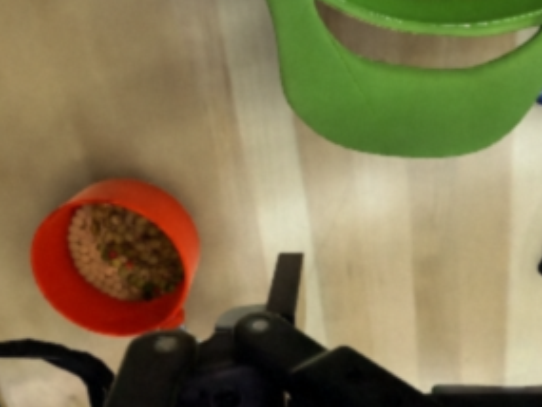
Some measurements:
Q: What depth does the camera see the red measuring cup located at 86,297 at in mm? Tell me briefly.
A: Maybe 279 millimeters.
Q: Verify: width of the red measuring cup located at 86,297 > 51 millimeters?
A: yes
